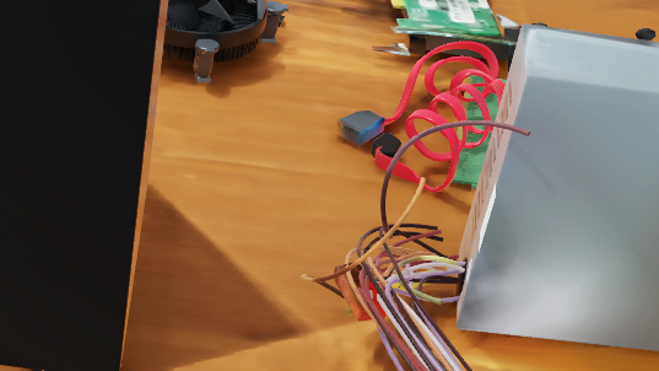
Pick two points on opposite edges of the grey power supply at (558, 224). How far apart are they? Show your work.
Real span ≈ 16.2 cm
Endpoints: (558, 28), (558, 340)
Apparent span = 340 - 28 = 312 px
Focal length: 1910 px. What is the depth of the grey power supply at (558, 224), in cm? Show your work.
Depth = focal length * real span / apparent span = 1910 * 16.2 / 312 = 99.2 cm
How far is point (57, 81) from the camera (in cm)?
81.0
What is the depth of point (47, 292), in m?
0.864
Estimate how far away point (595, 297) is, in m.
0.971
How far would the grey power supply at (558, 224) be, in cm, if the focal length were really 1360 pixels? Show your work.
Depth = focal length * real span / apparent span = 1360 * 16.2 / 312 = 70.6 cm
